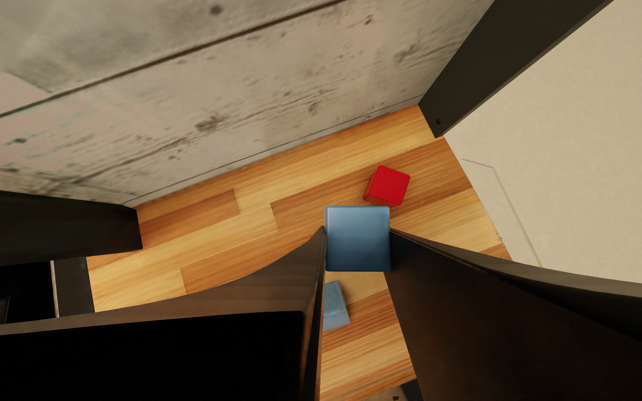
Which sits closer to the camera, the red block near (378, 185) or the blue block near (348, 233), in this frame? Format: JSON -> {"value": "blue block"}
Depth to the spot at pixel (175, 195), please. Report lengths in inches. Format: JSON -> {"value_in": 7.8}
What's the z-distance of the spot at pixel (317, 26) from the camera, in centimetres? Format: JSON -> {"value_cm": 9.1}
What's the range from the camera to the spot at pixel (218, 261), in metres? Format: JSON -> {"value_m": 0.187}
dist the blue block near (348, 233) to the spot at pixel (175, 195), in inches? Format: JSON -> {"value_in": 7.9}
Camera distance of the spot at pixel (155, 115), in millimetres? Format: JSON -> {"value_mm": 106}
